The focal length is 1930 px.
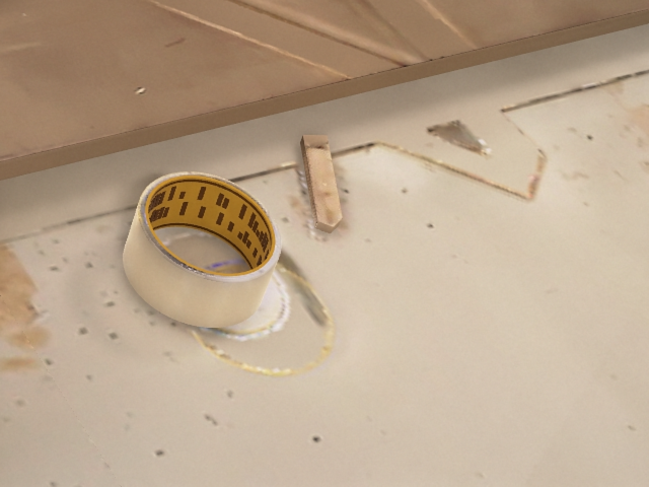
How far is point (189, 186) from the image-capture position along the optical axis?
3.831 ft

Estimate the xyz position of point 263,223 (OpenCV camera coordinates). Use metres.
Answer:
(-0.037, -0.012, 1.162)

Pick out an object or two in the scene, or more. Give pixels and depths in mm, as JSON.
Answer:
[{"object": "small wood offcut", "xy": [325, 197], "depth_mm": 1243}, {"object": "tape roll", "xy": [157, 284], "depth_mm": 1124}]

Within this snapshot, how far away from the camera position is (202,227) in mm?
1192

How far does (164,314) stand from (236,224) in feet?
0.269

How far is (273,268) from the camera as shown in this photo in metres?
1.135

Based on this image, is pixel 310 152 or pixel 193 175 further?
pixel 310 152

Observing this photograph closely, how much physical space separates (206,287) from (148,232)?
0.153 feet

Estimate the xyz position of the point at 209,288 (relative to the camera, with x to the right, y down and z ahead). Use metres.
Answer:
(-0.067, 0.026, 1.113)

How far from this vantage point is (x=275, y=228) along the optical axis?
3.788 ft

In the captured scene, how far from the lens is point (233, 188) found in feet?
3.832

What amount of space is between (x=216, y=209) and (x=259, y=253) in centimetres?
3.9

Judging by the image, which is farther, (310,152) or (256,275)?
(310,152)

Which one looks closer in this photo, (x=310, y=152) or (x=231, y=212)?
(x=231, y=212)

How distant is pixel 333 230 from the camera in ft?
4.043

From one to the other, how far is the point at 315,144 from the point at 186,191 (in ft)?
0.448

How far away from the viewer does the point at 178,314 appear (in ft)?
3.705

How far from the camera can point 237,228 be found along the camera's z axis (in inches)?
46.54
